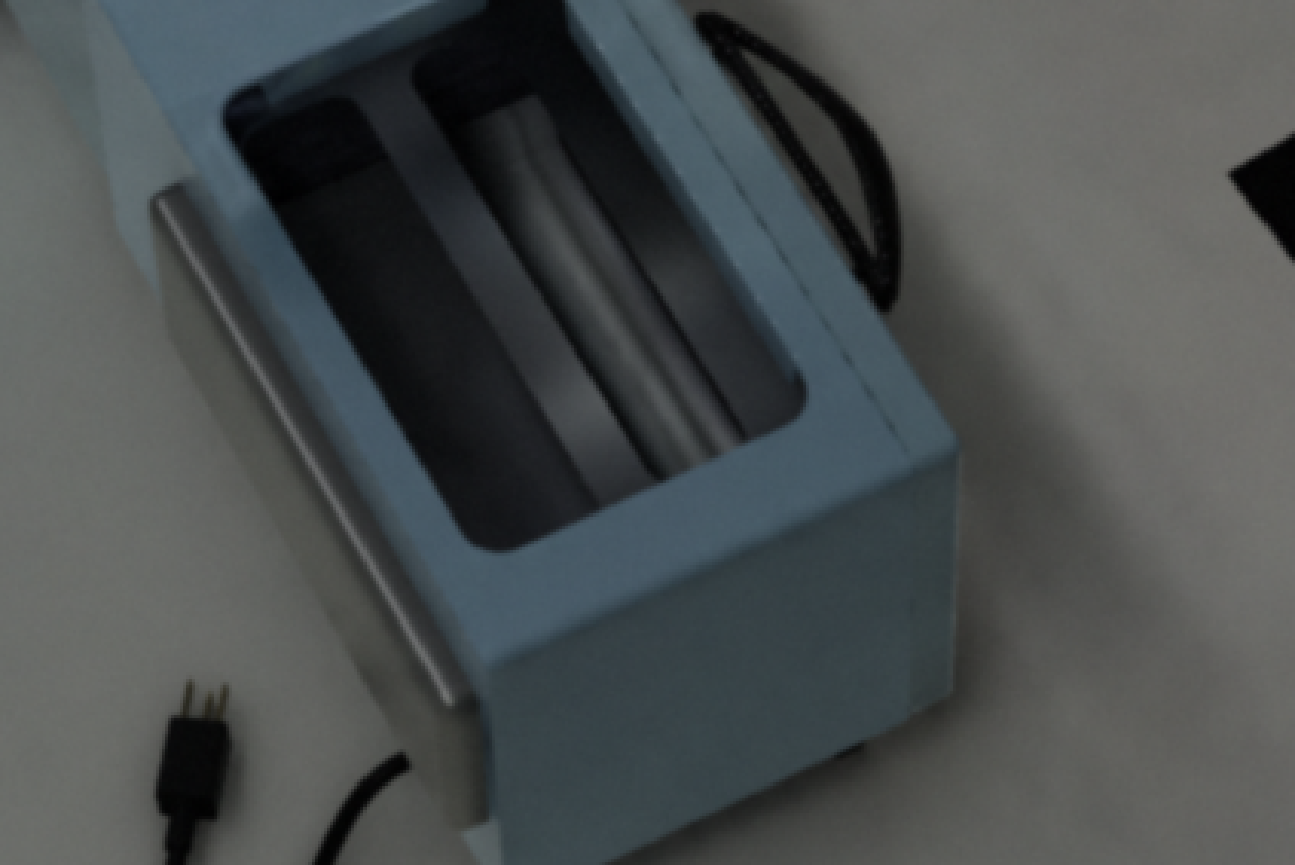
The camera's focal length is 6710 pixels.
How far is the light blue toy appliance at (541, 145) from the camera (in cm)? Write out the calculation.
Real size ≈ 23.3 cm
Edges: (168, 336), (757, 36)
Size in pixels = √((757 - 168)² + (336 - 36)²) = 661 px
Distance from the camera = focal length × real size / size in pixels = 6710 × 23.3 / 661 = 236.5 cm
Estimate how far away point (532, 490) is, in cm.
234.4
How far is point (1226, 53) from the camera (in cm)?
254.0
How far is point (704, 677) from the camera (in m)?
2.256
